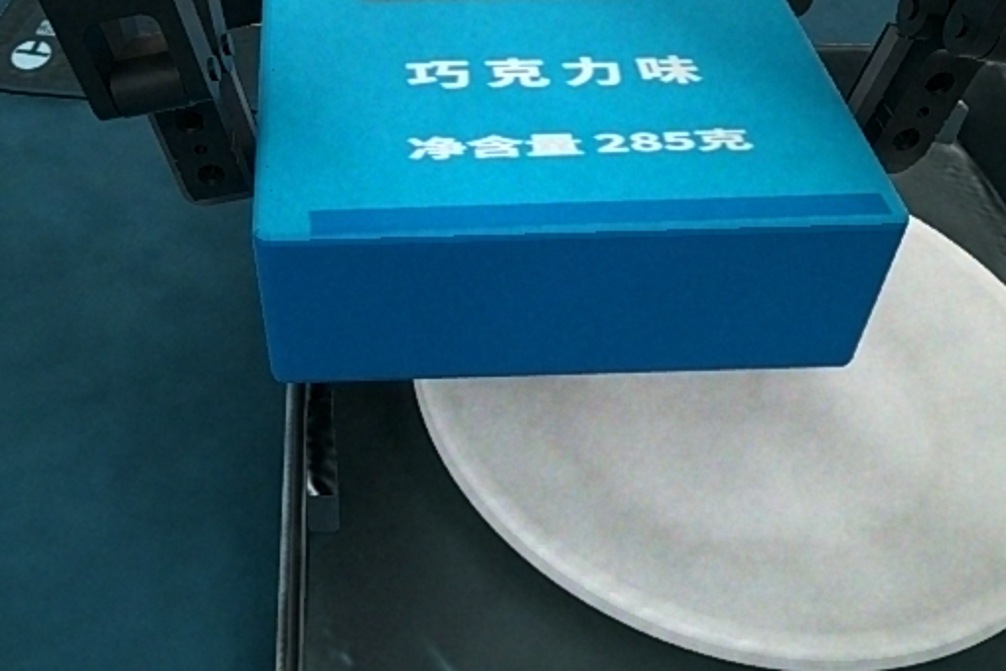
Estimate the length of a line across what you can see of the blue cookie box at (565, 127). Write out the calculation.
Actual size ≈ 14.2 cm
Opposite edges: (256, 135), (855, 121)
Apparent size = √((855 - 256)² + (135 - 121)²) = 599 px
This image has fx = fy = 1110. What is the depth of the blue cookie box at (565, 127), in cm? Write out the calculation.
Distance = focal length × actual size / apparent size = 1110 × 14.2 / 599 = 26.3 cm
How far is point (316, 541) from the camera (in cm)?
31.6
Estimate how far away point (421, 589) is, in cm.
30.6
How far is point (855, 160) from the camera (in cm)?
25.3
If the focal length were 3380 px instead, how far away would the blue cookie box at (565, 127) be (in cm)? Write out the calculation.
Distance = focal length × actual size / apparent size = 3380 × 14.2 / 599 = 80.1 cm
